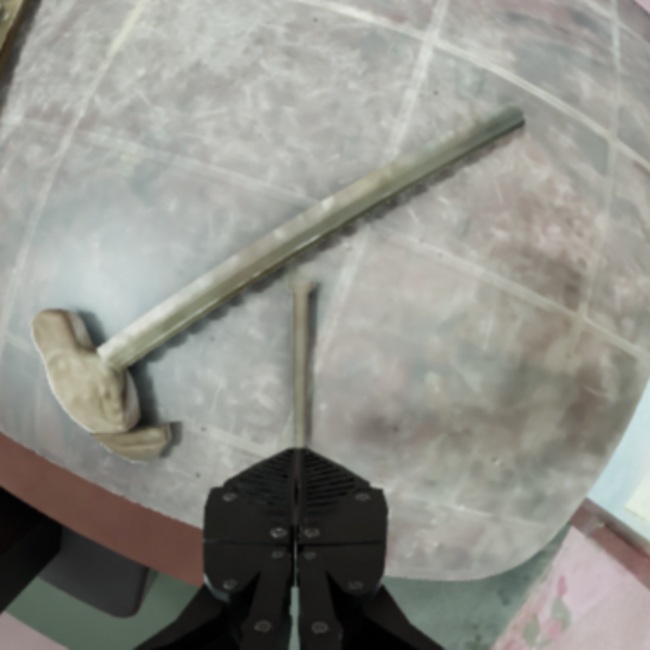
Query: Distance of the spot at pixel (392, 63) from the lens, in centimeters? Reply in plain English.
Result: The camera is 23.4 cm from the spot at pixel (392, 63).
Query: Which is closer to the gripper's fingertips, the spot at pixel (97, 266) or the spot at pixel (583, 484)? Reply in plain English.
Result: That would be the spot at pixel (97, 266).
Query: The spot at pixel (392, 63) is on the left or the right of the end effector? Reply in plain English.
Result: I'd say right.
